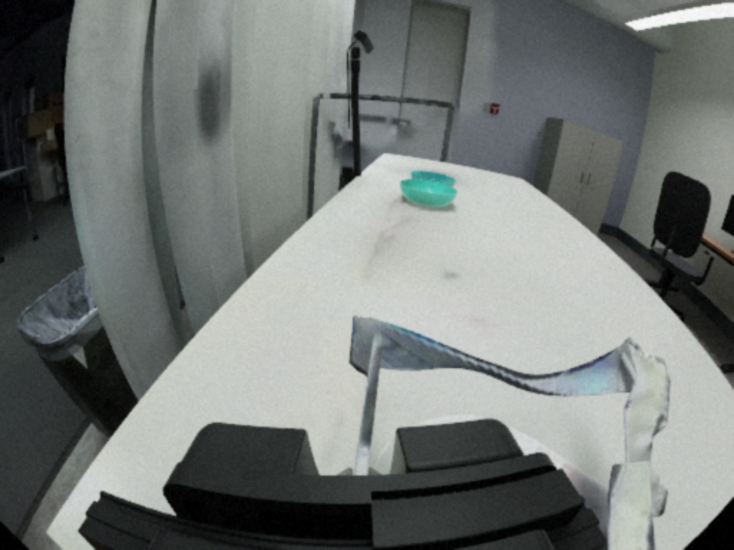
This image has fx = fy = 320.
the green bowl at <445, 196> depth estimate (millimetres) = 729
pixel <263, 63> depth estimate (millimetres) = 996
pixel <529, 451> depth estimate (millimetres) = 116
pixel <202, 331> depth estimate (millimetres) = 295
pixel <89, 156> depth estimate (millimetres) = 351
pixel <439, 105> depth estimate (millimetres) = 1519
